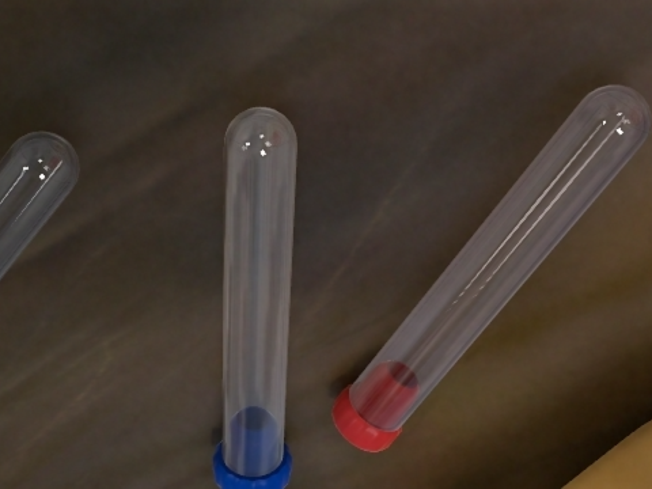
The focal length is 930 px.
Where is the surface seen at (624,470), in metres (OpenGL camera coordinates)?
(0.057, -0.044, -0.181)

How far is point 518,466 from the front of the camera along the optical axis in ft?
0.655

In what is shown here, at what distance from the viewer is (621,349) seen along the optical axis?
0.181 meters

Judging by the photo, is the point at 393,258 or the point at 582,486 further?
the point at 582,486

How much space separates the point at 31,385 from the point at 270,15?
8.9cm

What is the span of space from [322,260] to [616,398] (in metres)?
0.070

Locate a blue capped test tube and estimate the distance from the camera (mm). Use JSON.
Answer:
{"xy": [246, 151], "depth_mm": 139}

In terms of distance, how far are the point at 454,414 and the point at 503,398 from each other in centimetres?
1.0

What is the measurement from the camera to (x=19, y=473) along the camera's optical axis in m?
0.194

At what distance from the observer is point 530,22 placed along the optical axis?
0.141 metres

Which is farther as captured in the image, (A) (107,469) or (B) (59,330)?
(A) (107,469)

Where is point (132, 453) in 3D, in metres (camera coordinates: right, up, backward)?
(-0.040, -0.043, -0.192)

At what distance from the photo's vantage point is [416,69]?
144 millimetres

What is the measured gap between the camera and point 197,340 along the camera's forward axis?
174 mm

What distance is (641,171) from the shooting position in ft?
0.517

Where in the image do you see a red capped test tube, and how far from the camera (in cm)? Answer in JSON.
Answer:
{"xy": [412, 348], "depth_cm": 16.5}

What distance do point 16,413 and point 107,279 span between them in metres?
0.040

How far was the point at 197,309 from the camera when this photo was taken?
0.170 metres

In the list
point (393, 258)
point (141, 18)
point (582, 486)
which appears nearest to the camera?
point (141, 18)
